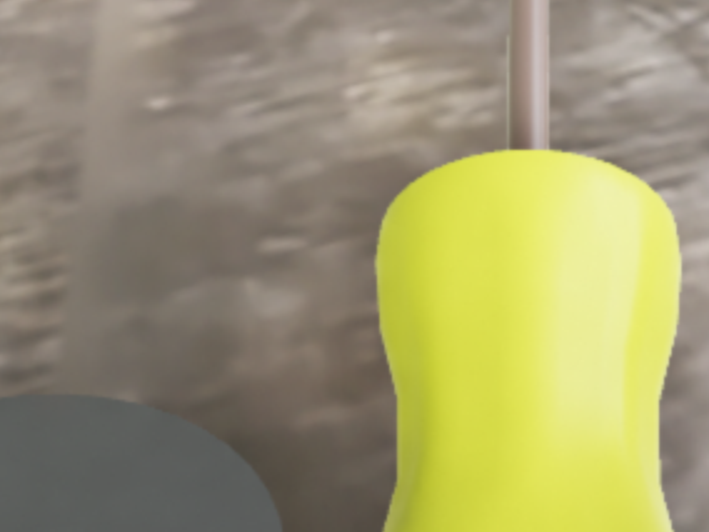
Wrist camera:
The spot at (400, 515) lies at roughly 112 millimeters from the camera.
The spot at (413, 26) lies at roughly 182 millimeters from the camera.
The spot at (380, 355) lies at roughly 159 millimeters from the camera.
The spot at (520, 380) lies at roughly 113 millimeters from the camera.
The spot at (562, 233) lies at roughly 117 millimeters from the camera.
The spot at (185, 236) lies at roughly 168 millimeters from the camera.
